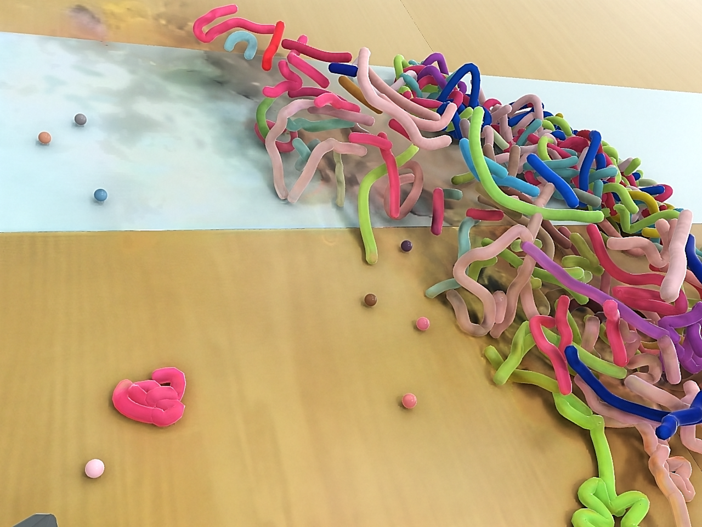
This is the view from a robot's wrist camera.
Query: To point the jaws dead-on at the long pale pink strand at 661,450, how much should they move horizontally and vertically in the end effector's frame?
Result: In gripper coordinates, pointing the fingers straight at the long pale pink strand at 661,450 calls for a shift of 0.145 meters to the right and 0.132 meters down.
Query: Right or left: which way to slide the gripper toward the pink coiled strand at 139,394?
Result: It's left for the pink coiled strand at 139,394.
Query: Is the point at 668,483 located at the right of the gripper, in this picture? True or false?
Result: true
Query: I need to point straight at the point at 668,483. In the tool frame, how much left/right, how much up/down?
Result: The in-plane displacement from the gripper axis to the point at 668,483 amounts to 0.140 meters to the right and 0.134 meters down.
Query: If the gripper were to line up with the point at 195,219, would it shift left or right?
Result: Left.
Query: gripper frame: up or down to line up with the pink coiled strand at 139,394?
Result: In the gripper frame, pointing straight at the pink coiled strand at 139,394 requires the gripper to move down.
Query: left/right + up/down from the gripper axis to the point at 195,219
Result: The alignment correction needed for the point at 195,219 in the end effector's frame is 0.104 meters to the left and 0.041 meters down.
